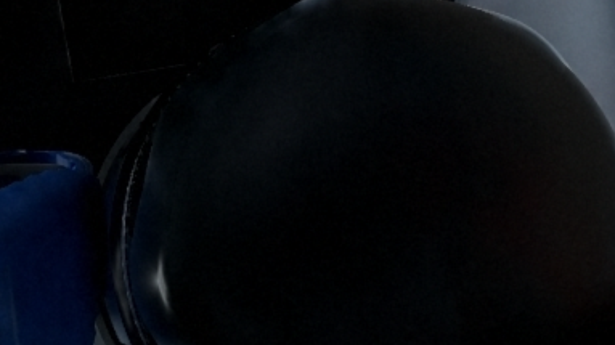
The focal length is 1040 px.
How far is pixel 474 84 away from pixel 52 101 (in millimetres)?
71

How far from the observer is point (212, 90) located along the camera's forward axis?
77 millimetres

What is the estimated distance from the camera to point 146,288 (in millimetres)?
78

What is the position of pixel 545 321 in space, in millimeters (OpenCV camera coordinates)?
(17, 11, 76)

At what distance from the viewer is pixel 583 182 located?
79mm

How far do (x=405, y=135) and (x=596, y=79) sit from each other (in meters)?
0.07

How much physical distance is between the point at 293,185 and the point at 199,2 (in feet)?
0.26

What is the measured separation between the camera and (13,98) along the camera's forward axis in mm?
131

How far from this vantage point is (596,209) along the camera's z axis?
0.258 feet

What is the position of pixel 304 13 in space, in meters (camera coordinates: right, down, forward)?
(0.000, -0.012, 0.080)

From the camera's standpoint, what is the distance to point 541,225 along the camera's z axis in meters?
0.08

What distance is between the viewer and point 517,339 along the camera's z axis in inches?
2.98

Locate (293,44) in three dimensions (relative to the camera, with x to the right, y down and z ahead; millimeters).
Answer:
(-1, -9, 76)

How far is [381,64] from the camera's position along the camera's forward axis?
76mm

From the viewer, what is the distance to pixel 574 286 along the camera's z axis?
0.253ft

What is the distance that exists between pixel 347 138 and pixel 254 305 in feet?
0.04

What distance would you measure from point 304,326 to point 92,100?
0.229 feet
